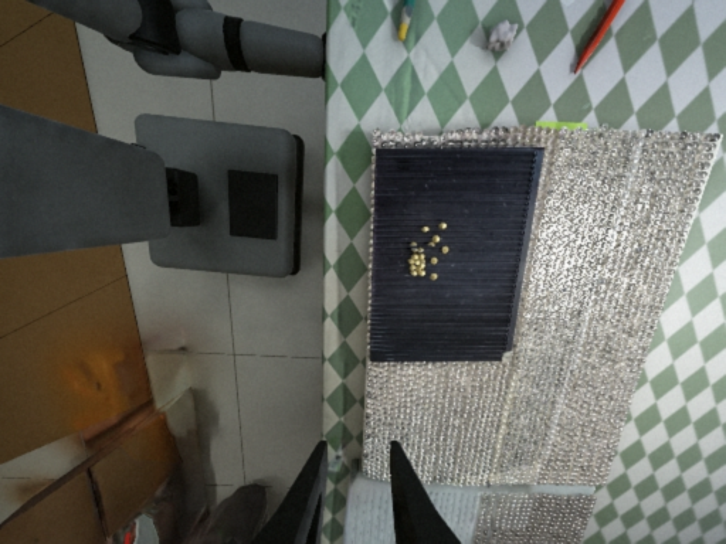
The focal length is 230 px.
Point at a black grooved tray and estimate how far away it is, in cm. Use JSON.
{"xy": [447, 184], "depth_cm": 20.0}
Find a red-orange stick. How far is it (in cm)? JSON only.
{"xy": [589, 48], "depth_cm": 19.5}
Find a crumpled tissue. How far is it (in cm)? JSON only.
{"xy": [508, 30], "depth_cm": 18.5}
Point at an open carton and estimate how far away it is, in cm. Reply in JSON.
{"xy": [71, 519], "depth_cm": 98.3}
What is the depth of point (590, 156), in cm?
19.9
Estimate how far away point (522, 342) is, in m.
0.241
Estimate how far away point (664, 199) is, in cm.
20.7
